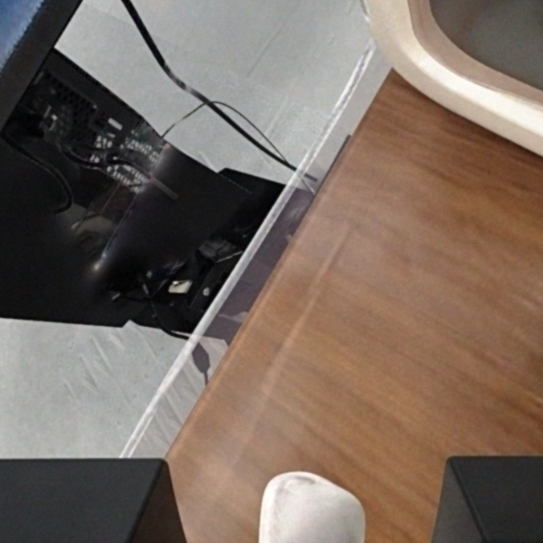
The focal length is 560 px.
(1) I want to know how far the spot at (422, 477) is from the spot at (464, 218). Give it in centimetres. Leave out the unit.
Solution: 9.9
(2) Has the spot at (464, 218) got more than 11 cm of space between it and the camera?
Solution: yep
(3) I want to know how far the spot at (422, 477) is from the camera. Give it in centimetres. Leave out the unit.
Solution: 21.1
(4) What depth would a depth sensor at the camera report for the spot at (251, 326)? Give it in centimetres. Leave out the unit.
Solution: 24.3
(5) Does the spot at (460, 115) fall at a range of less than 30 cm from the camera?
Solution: yep
